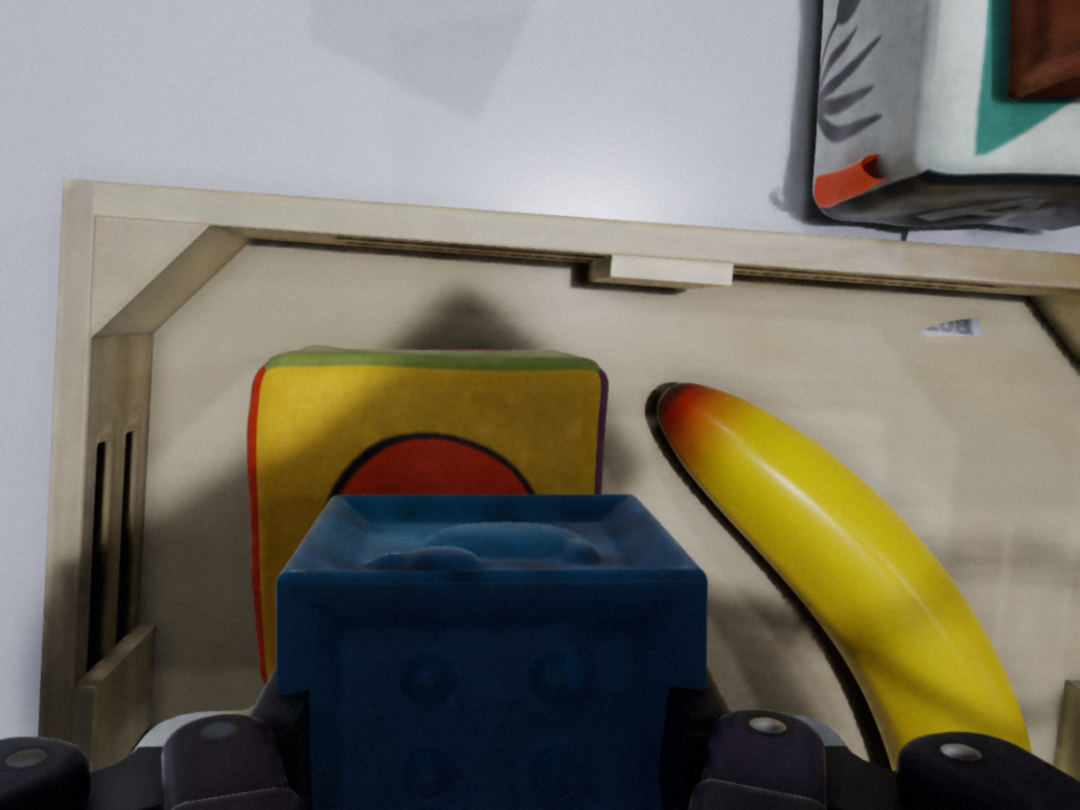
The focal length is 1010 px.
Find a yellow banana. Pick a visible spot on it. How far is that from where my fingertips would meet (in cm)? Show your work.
Where the fingertips would meet: pixel (489, 680), depth ≈ 15.8 cm
Yellow banana: pixel (938, 639), depth ≈ 26.3 cm
Forward = object depth − fingertip depth = 26.3 − 15.8 = 10.5 cm
Right of the fingertips ≈ 11.7 cm
Down from the fingertips ≈ 2.2 cm
Straight-line distance = √(forward² + right² + down²) = √(10.5² + 11.7² + 2.2²) = 15.9 cm
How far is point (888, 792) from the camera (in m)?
0.107
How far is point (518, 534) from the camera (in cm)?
15.3
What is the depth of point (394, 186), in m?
0.297
